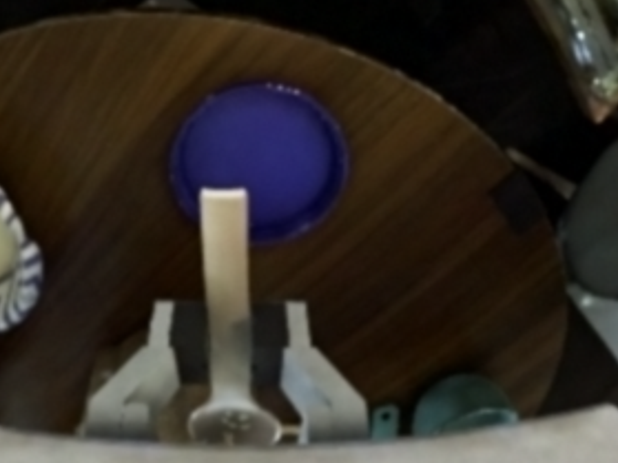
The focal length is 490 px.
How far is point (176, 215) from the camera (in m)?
0.293
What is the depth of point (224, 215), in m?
0.104
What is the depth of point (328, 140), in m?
0.267
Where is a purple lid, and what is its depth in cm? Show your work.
Position in the image: (264, 131)
Opposite edges: (179, 131), (342, 190)
Size in the image = sqrt((342 - 179)^2 + (190 - 131)^2) = 173 px
True size ≈ 9.4 cm
Distance from the camera = focal length * true size / size in the image = 490 * 9.4 / 173 = 26.6 cm
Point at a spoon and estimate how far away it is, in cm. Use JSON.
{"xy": [235, 355], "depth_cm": 14.0}
